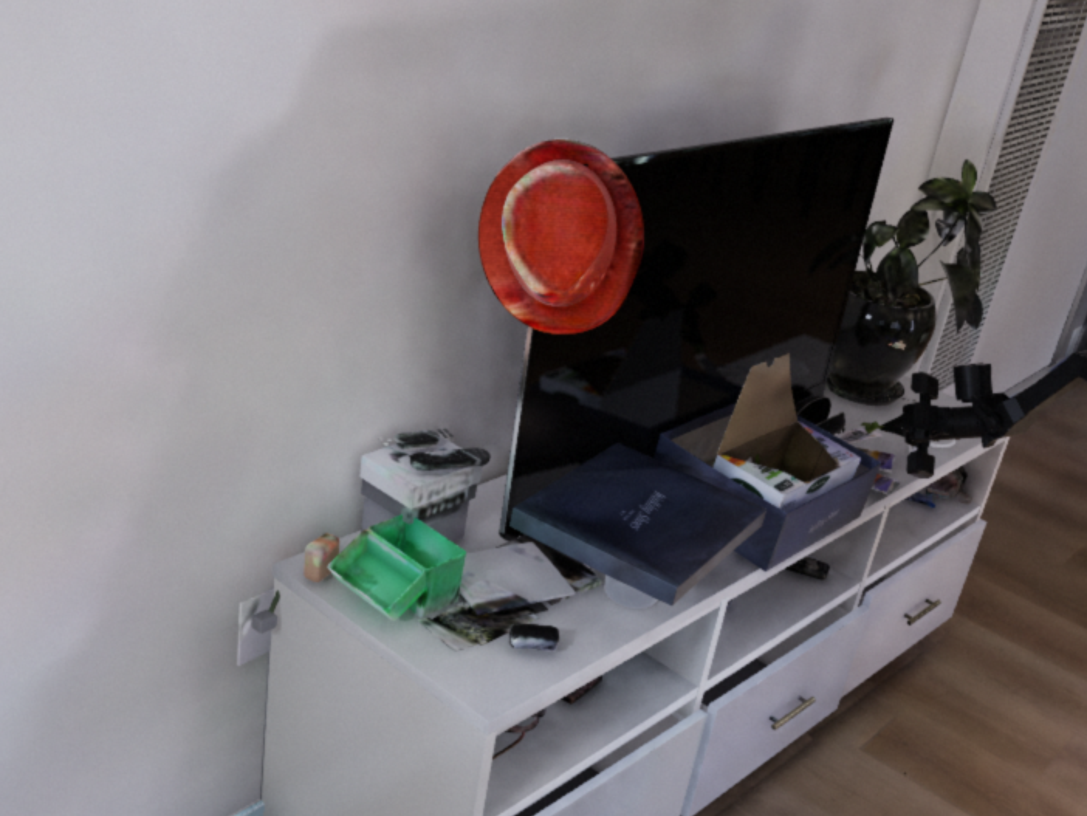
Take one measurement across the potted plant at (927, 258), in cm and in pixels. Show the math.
Real span ≈ 43.4 cm
Opposite edges: (895, 383), (948, 178)
Apparent span = √((948 − 895)² + (383 − 178)²) = 212 px
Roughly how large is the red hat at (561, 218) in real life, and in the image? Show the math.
Real span ≈ 26.2 cm
Opposite edges: (561, 139), (561, 334)
Apparent span = 334 − 139 = 195 px
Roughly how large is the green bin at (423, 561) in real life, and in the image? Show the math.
Real span ≈ 16.8 cm
Opposite edges: (360, 534), (452, 603)
Apparent span = √((452 − 360)² + (603 − 534)²) = 115 px
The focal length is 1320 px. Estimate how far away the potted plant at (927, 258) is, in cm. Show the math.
Distance from the camera = focal length × real span ÷ apparent span = 1320 × 43.4 ÷ 212 = 270.2 cm
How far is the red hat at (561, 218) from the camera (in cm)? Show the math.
Distance from the camera = focal length × real span ÷ apparent span = 1320 × 26.2 ÷ 195 = 177.4 cm
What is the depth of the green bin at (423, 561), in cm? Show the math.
Distance from the camera = focal length × real span ÷ apparent span = 1320 × 16.8 ÷ 115 = 192.8 cm
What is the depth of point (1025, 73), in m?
3.08
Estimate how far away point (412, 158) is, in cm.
181.0
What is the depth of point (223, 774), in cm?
207.4
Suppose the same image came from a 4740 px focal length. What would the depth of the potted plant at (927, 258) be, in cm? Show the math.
Distance from the camera = focal length × real span ÷ apparent span = 4740 × 43.4 ÷ 212 = 970.4 cm
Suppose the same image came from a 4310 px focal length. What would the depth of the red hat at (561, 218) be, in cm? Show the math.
Distance from the camera = focal length × real span ÷ apparent span = 4310 × 26.2 ÷ 195 = 579.1 cm
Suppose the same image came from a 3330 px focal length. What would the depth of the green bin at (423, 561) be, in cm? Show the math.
Distance from the camera = focal length × real span ÷ apparent span = 3330 × 16.8 ÷ 115 = 486.5 cm
